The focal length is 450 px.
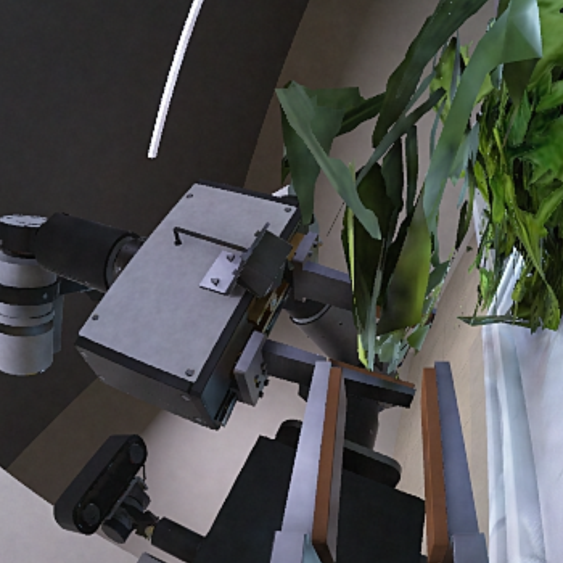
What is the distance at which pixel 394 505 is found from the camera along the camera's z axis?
0.532m

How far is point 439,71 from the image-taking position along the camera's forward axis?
0.177 m

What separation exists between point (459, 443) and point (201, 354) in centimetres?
15.2

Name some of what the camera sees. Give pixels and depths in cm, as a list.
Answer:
- green leafy stalk (462, 89): 12.7 cm

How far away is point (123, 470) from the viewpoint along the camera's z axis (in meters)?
0.512

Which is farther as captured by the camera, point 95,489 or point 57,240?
point 95,489

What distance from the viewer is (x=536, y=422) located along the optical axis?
307 mm

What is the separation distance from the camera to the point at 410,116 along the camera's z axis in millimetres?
143

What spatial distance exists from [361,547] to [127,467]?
30.5cm

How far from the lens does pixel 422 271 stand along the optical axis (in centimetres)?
12.6

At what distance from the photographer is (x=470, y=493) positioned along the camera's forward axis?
0.076 meters

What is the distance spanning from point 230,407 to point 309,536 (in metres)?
0.161

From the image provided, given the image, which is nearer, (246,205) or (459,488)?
(459,488)

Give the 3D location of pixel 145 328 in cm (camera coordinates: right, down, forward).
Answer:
(-7.2, 2.3, 23.0)

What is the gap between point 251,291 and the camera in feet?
0.755

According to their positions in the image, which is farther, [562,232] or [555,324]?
[555,324]

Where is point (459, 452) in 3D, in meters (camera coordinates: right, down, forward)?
(0.036, 0.036, 0.084)

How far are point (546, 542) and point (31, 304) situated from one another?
0.394 metres
